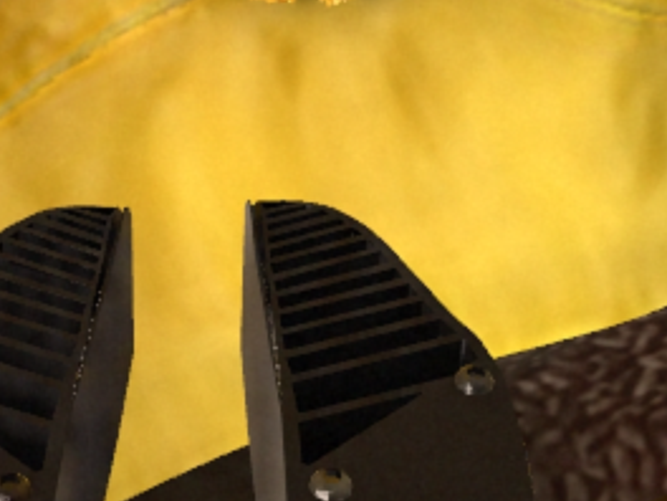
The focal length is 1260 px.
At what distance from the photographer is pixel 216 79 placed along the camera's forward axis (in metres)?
0.249

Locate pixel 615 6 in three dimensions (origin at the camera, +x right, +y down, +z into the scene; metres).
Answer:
(0.051, -0.044, 0.234)

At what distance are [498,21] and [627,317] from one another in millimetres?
62

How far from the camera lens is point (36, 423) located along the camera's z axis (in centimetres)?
12.1

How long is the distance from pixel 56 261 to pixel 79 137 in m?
0.108

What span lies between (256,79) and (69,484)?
0.139m

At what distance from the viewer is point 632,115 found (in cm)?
24.1

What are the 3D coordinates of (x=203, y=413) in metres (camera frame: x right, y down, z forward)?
(-0.027, 0.034, 0.262)

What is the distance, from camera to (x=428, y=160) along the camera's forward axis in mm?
250

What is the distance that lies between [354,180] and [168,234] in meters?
0.040

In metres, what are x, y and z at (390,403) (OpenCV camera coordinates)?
(0.006, 0.015, 0.126)

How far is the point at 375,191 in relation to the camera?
0.820 ft

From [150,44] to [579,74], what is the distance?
82mm

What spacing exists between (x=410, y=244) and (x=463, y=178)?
0.016m

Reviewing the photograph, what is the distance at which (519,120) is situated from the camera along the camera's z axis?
0.244 metres

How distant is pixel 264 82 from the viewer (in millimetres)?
250

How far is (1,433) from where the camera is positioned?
0.123m

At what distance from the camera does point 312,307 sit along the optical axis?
5.41 inches
